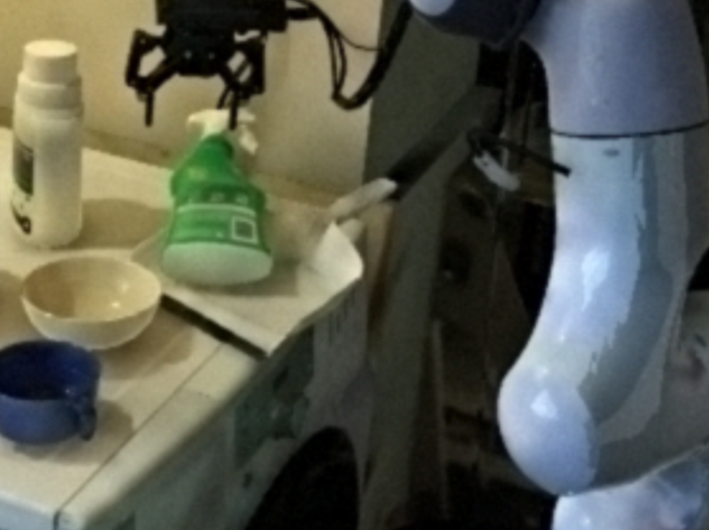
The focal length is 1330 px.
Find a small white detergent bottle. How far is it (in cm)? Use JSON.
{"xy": [39, 202], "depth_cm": 152.3}
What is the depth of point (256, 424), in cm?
134.2
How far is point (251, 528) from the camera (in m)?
1.34
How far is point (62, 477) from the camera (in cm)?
114.5
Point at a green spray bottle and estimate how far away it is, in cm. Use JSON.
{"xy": [223, 200], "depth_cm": 150.4}
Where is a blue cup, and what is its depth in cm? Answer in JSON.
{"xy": [44, 426], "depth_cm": 117.0}
